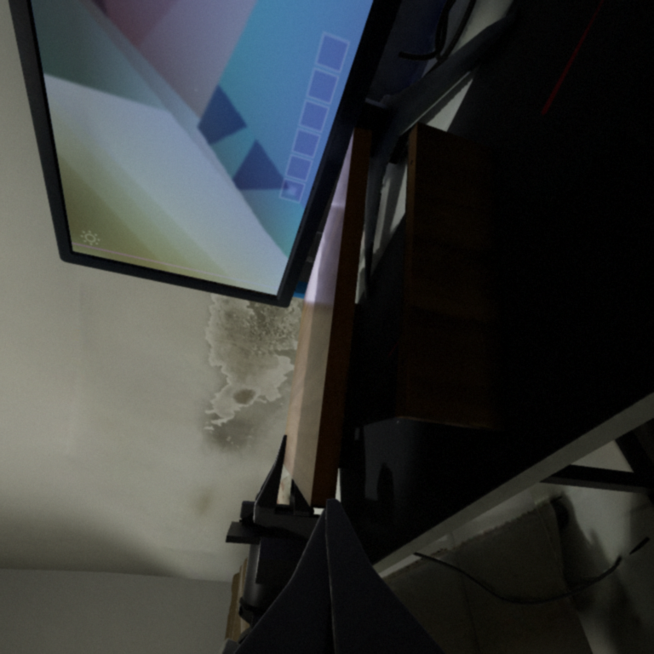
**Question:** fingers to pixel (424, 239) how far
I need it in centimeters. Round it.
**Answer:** 19 centimeters

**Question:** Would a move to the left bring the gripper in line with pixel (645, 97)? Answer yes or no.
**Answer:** No

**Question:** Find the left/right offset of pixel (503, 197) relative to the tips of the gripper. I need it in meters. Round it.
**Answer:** 0.12 meters to the right

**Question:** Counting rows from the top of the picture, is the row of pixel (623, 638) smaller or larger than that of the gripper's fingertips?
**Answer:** Larger

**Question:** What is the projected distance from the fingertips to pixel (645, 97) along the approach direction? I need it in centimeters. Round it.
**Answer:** 13 centimeters

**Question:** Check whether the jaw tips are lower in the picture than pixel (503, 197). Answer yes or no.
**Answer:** Yes

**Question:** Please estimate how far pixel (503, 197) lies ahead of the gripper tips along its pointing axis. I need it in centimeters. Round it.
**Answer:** 21 centimeters

